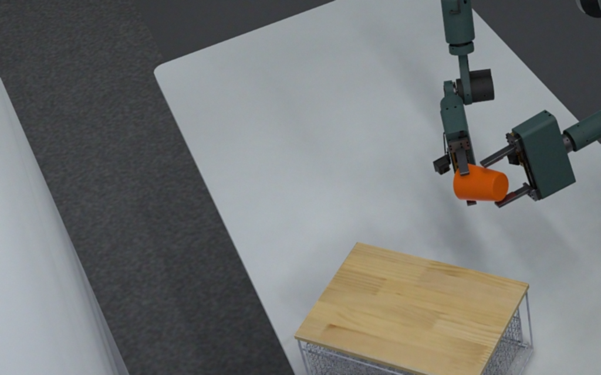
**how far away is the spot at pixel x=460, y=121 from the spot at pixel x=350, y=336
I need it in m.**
The vector from the spot at pixel x=350, y=336 to the spot at pixel x=460, y=121 has a length of 0.46m.

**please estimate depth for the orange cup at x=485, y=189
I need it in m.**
The range from the camera to the orange cup at x=485, y=189 is 2.32m.

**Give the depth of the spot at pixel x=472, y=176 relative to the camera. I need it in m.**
Relative to the camera, the spot at pixel x=472, y=176 sits at a depth of 2.34m.

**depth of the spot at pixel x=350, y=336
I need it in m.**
In this image, the depth of the spot at pixel x=350, y=336 is roughly 2.31m.

